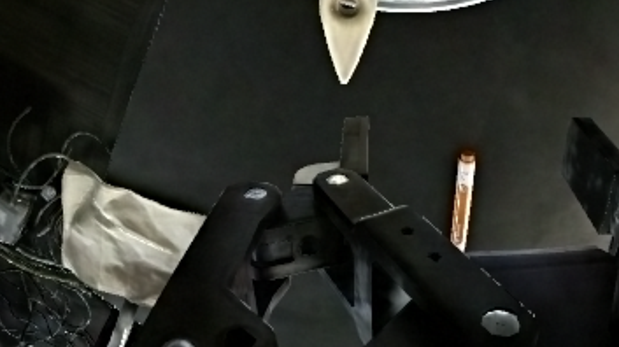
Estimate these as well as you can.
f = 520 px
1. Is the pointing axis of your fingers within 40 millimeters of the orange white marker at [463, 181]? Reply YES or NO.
NO
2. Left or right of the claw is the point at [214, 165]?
left
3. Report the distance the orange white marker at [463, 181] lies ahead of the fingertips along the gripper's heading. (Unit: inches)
5.0
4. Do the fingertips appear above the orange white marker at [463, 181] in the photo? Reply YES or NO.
YES
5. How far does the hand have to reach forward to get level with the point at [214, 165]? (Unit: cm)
13.9
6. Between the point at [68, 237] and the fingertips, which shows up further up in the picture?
the fingertips
